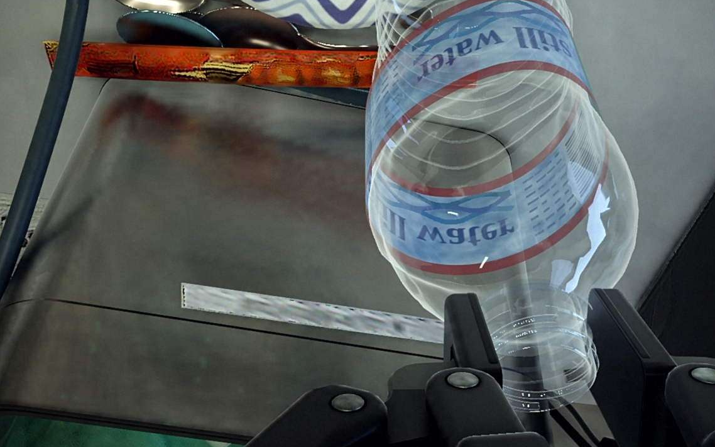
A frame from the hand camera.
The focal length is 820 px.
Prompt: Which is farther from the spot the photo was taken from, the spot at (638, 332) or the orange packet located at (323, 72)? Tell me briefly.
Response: That's the orange packet located at (323, 72).

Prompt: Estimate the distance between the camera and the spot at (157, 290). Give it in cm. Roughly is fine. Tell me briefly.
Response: Roughly 33 cm from the viewpoint.

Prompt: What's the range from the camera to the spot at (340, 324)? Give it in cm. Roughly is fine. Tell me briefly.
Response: It's about 34 cm away.

